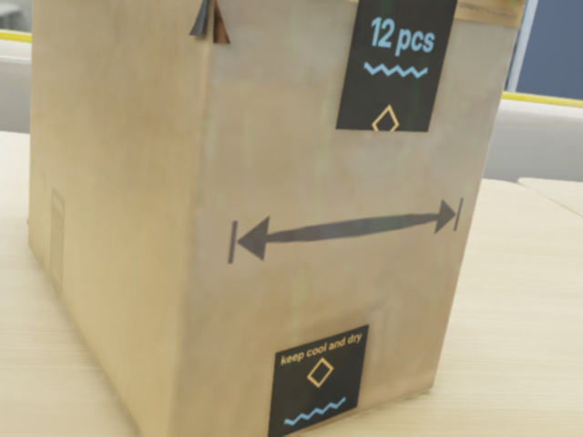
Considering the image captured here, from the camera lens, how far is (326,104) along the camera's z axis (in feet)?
0.996

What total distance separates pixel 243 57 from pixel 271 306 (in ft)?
0.427

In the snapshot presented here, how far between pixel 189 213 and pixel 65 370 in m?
0.191

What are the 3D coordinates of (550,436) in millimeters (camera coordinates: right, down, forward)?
(171, 144, 414)

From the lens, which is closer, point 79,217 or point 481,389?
point 79,217

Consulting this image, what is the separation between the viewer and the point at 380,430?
1.296ft

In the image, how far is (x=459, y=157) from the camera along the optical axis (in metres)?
0.378

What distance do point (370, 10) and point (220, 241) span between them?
5.17 inches

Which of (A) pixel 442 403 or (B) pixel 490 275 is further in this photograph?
(B) pixel 490 275

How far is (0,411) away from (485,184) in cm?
91.8

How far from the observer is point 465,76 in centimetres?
35.6

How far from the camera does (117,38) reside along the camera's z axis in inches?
13.64

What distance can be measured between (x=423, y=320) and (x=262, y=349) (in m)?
0.127

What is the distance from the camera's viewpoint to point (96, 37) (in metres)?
0.377

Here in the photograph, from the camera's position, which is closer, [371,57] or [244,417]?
[371,57]

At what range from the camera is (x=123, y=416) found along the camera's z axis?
14.68 inches

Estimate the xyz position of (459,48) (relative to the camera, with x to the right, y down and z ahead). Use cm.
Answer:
(9.3, -9.4, 34.6)

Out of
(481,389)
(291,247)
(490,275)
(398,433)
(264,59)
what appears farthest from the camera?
(490,275)

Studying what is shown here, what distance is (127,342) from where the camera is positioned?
0.361 m

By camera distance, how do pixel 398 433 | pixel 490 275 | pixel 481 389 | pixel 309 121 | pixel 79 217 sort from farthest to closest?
pixel 490 275 → pixel 481 389 → pixel 79 217 → pixel 398 433 → pixel 309 121

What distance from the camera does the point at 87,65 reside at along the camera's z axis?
394mm

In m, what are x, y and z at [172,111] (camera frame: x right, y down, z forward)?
(-0.055, -0.049, 0.289)

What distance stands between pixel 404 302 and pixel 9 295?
30.9 centimetres
